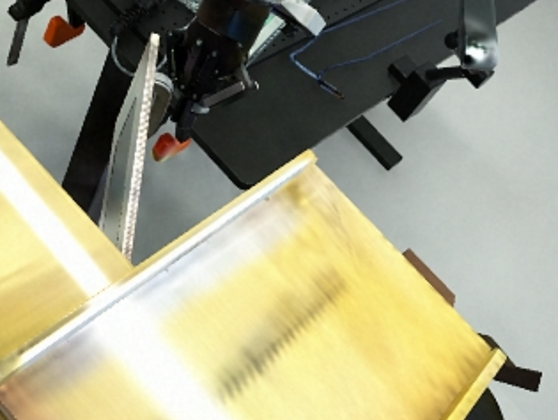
The camera is separated from the point at (50, 312) by 623 mm.
The real-world distance between the microwave door near (131, 116) and the point at (364, 376) is approximately 378 mm.
Looking at the point at (25, 311) and the microwave door near (131, 116), the one further back is the microwave door near (131, 116).
Between the point at (18, 280) and the point at (108, 218), the object deeper in the scene is the point at (108, 218).
The scene depth at the point at (364, 376) is 685 mm.
